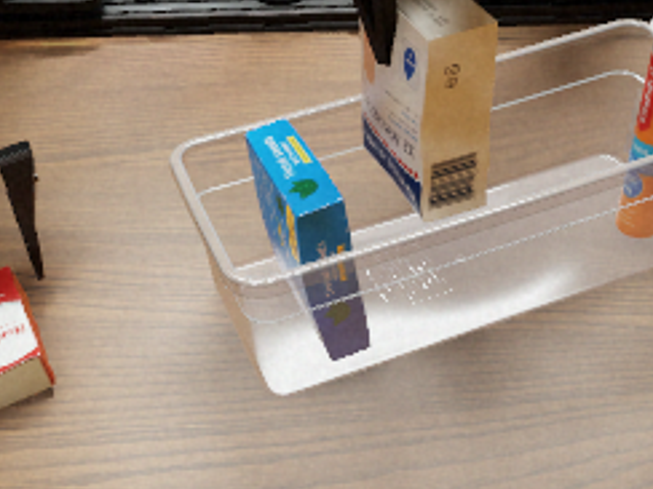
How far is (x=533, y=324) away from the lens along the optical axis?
0.502m

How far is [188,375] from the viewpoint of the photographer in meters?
0.488

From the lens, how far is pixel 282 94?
714 mm

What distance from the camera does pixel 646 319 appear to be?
1.642 ft

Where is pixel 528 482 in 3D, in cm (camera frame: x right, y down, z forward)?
(9.8, 11.7, 42.2)

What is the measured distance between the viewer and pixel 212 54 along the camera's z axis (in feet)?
2.539

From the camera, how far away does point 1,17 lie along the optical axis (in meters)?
0.825

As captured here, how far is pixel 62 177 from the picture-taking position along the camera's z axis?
25.38 inches

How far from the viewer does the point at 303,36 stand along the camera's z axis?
2.587ft

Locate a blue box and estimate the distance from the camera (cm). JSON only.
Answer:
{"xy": [319, 225], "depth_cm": 42.1}
